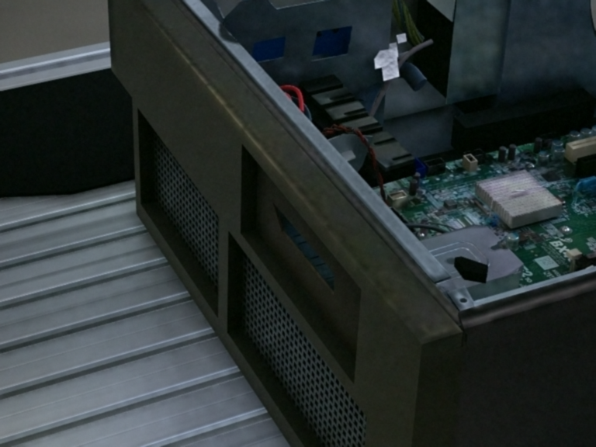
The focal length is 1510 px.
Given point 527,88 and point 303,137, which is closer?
point 303,137

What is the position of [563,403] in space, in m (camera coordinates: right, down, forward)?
(0.129, 0.088, 0.733)

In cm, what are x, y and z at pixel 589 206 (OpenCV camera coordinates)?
(19.8, -1.1, 102.5)

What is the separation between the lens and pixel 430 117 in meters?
1.138

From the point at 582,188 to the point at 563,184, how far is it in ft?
0.053

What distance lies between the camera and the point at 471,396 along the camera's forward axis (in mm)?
699

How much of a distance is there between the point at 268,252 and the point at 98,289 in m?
0.176

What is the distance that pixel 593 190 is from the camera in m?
1.036

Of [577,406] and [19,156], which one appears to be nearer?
[577,406]

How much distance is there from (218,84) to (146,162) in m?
0.171

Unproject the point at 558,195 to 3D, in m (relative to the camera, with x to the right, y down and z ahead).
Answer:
(0.179, -0.019, 1.036)

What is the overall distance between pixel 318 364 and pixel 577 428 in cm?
14.3

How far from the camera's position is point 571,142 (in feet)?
3.522

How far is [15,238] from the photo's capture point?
1010 millimetres

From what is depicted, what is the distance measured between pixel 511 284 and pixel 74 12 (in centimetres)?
198.5

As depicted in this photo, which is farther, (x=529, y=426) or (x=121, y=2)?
(x=121, y=2)

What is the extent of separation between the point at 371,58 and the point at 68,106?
26.1 centimetres

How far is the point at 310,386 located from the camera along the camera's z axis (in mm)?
823

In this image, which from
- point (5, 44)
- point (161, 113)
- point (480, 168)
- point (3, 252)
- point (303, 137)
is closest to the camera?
point (303, 137)

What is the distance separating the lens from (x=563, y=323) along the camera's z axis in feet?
2.296

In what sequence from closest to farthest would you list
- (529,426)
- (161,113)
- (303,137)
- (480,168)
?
(529,426), (303,137), (161,113), (480,168)

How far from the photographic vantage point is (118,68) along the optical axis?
3.261 ft

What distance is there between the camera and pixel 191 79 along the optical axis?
864 mm
